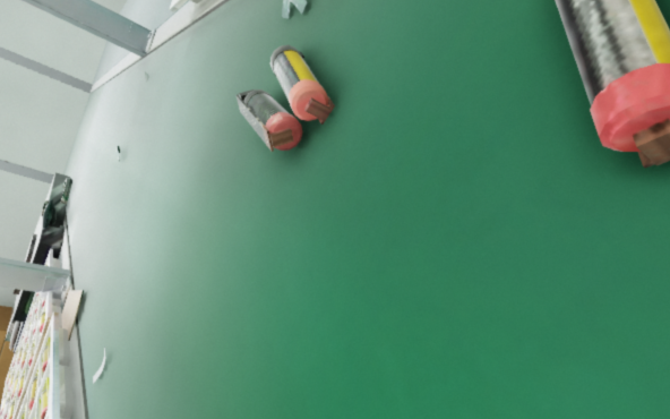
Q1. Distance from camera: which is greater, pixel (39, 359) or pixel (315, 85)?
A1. pixel (39, 359)

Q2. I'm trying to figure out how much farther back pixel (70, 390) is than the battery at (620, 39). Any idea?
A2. 0.385 m

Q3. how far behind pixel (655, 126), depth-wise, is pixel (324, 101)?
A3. 0.120 m

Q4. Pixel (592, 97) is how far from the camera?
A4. 0.090 m

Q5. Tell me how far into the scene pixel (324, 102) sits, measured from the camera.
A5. 0.202 m

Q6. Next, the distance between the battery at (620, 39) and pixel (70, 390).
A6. 0.564 m

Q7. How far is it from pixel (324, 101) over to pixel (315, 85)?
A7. 0.008 m

